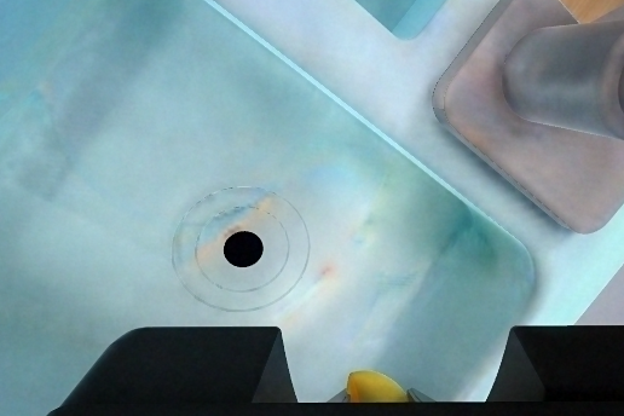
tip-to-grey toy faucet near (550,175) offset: right by 6.0 cm, then up by 7.8 cm, then forward by 2.2 cm
